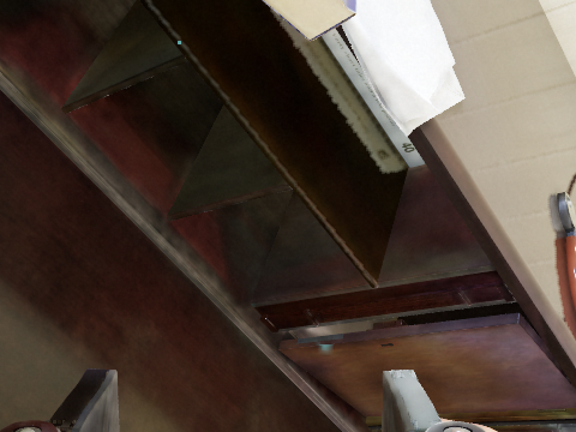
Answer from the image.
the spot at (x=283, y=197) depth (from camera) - 29.8 inches
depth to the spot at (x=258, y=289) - 27.3 inches
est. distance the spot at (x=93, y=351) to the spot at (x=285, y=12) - 11.9 inches
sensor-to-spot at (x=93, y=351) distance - 21.7 inches
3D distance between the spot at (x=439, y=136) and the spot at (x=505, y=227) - 3.7 inches
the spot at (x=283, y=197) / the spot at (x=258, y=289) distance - 4.2 inches
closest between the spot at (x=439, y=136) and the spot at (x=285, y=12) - the spot at (x=285, y=12)
